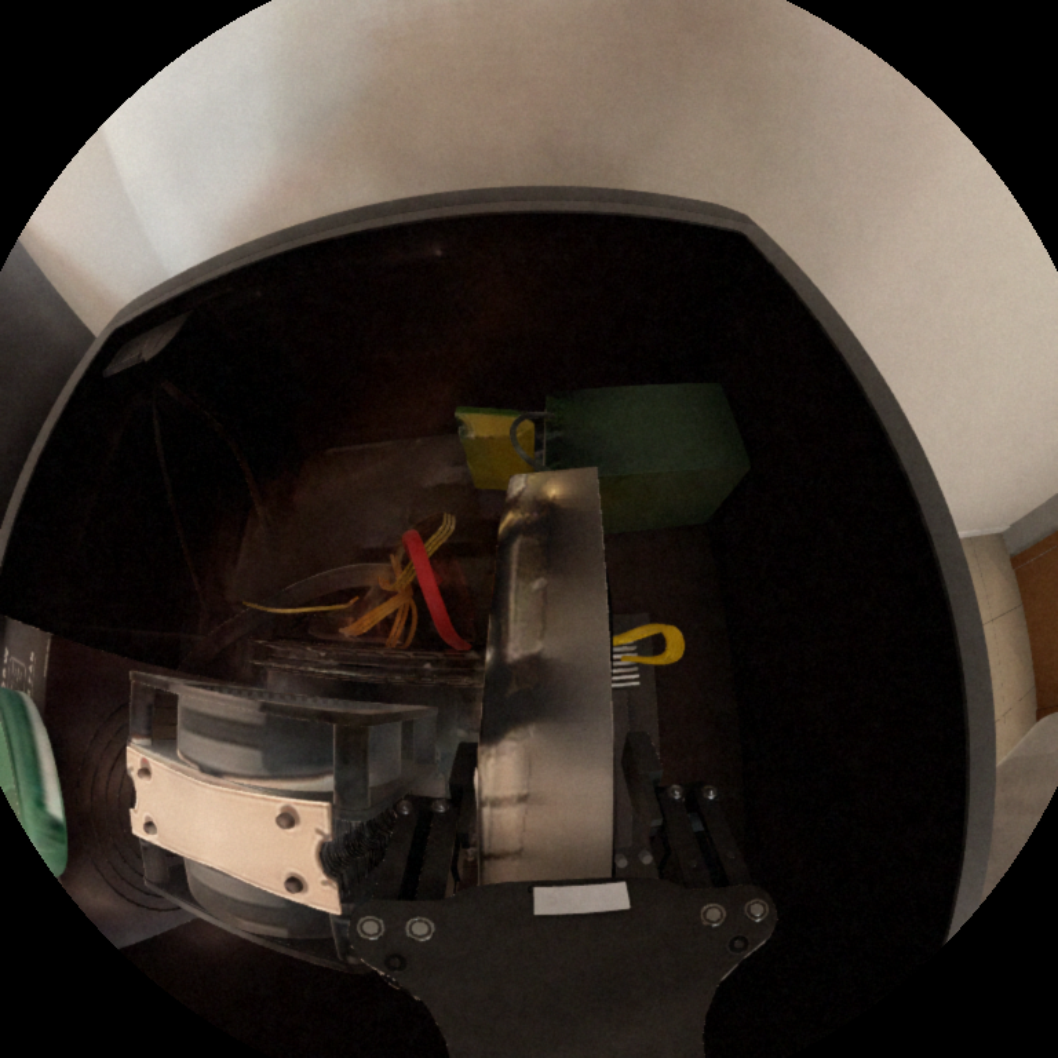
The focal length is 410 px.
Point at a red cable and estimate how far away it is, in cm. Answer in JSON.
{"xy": [444, 630], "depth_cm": 17.8}
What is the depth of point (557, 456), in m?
0.196
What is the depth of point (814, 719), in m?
0.136
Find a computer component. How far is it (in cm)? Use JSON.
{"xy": [554, 576], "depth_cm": 12.4}
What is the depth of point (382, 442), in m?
0.291
